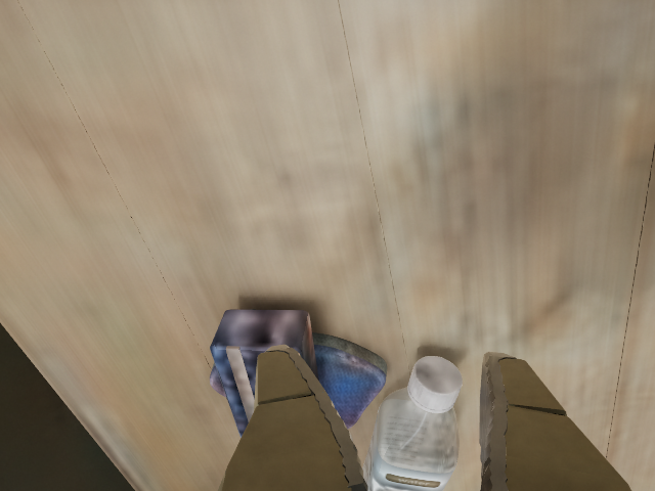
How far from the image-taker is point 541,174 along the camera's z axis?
0.256 m

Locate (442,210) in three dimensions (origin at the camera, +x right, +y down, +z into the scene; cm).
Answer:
(6.7, -2.1, 27.5)

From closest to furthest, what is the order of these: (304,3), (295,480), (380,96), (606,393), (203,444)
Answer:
(295,480) < (304,3) < (380,96) < (606,393) < (203,444)

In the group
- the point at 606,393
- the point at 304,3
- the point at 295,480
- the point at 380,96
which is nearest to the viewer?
the point at 295,480

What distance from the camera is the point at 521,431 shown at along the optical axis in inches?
4.63

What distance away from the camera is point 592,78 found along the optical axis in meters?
0.226

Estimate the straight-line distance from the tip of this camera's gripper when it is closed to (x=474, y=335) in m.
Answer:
0.164

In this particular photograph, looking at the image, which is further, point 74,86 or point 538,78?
point 74,86

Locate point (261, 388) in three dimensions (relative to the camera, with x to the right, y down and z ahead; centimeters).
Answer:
(-1.9, 4.2, 13.9)

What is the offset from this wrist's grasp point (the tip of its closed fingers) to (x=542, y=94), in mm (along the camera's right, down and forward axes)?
(84, -124, 48)

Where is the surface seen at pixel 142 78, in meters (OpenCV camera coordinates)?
(-0.096, -0.087, 0.251)

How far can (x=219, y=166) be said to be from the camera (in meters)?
0.275

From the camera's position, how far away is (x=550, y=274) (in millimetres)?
292

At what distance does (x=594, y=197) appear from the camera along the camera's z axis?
10.25 inches

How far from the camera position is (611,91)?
228 millimetres

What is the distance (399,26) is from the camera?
0.731 feet

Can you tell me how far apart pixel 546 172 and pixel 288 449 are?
213 millimetres

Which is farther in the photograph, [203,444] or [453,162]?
[203,444]

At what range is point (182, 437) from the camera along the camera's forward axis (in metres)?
0.434

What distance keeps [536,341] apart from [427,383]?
0.282 feet

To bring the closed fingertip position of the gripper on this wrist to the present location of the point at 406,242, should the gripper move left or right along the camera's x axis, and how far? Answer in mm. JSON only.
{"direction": "right", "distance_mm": 26}

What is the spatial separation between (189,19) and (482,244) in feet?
0.660

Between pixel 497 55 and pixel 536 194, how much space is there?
0.267ft

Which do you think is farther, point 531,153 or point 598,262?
point 598,262

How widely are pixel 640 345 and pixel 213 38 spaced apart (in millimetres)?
328

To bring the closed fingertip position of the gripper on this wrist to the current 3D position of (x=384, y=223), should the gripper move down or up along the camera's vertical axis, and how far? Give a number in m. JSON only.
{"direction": "up", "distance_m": 0.062}

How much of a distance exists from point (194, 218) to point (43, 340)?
0.184 m
